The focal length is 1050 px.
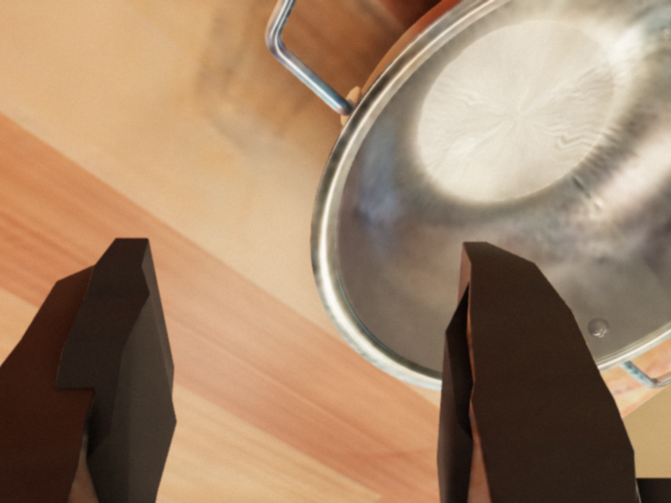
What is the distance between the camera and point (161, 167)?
0.191 m

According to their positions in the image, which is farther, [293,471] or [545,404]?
[293,471]

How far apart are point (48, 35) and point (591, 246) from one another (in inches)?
4.62

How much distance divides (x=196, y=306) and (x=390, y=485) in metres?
0.086

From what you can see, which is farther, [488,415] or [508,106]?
[508,106]

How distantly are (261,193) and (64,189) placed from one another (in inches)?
1.43

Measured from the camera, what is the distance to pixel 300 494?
26.3 cm

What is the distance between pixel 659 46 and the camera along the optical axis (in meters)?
0.197

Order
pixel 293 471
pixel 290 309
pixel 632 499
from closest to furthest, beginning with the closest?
pixel 632 499, pixel 290 309, pixel 293 471

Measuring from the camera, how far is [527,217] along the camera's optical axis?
219mm

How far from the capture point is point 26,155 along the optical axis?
7.19 inches

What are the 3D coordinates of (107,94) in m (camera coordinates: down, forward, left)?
(-0.027, 0.179, 0.039)

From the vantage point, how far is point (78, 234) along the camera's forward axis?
0.642ft

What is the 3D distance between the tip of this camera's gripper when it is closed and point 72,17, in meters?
0.065

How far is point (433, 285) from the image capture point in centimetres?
21.3

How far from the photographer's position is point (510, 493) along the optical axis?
0.320ft

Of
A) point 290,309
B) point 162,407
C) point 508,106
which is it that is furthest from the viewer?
point 290,309

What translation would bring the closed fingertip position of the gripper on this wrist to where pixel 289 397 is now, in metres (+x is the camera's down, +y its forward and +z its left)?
(0.028, 0.099, 0.007)

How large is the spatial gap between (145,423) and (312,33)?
0.270 feet

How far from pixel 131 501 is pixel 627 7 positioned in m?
0.127

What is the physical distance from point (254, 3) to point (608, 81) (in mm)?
73

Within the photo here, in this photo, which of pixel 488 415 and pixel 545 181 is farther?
pixel 545 181

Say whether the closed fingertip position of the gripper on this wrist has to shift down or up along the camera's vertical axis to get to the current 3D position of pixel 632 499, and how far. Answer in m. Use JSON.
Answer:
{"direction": "down", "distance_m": 0.017}

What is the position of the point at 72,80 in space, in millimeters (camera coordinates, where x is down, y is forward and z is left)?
(-28, 176, 44)

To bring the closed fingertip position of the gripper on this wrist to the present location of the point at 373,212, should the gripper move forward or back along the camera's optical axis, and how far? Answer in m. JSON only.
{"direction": "forward", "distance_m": 0.061}

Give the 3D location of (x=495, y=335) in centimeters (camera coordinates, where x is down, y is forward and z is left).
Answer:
(0.9, 11.4, -1.8)

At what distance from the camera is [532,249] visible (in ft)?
0.723
